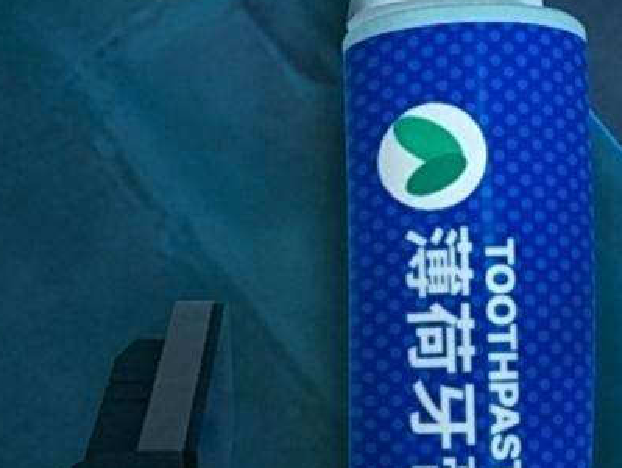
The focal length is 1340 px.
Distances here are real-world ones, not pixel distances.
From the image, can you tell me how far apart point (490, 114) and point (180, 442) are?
2.75 inches

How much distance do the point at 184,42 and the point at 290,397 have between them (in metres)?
0.063

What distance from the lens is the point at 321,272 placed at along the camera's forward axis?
0.223 m

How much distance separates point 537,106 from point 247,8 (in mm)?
62

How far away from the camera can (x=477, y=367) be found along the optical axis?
18.6cm

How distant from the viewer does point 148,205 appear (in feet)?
0.739

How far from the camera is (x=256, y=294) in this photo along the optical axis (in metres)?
0.222

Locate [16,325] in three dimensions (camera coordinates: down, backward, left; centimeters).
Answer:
(1.5, -22.2, 4.9)

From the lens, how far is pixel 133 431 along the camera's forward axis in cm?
15.7

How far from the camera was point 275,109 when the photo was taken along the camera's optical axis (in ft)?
0.747

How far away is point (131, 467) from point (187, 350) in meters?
0.028

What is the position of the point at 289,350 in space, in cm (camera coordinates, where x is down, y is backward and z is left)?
(1.9, -22.0, 0.4)

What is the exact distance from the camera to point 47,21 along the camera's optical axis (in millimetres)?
231

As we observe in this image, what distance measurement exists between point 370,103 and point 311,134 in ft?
0.102

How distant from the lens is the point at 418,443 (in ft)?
0.614

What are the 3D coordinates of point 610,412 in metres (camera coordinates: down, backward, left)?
(0.029, -0.217, -0.049)

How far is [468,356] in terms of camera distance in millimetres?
186
